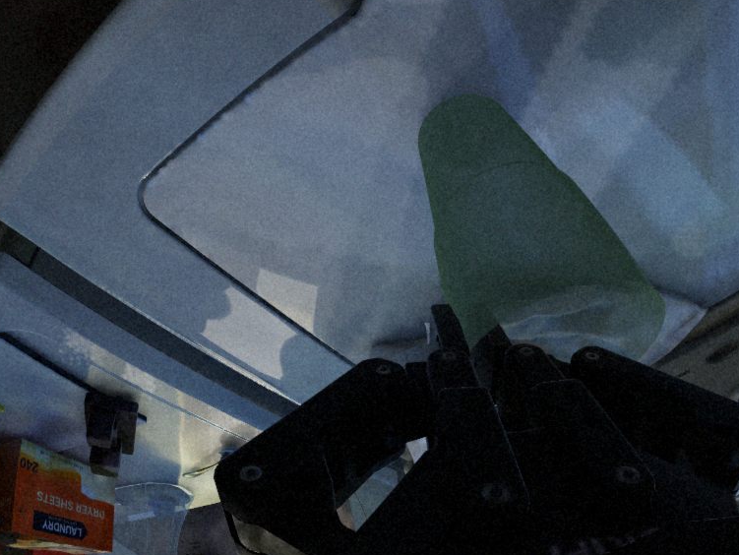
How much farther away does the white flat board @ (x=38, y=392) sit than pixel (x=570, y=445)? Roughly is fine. 33 centimetres
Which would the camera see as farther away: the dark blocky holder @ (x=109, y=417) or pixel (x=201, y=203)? The dark blocky holder @ (x=109, y=417)
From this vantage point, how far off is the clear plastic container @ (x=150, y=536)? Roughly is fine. 58 centimetres
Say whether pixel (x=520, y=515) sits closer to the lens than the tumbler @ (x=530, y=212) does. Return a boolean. True
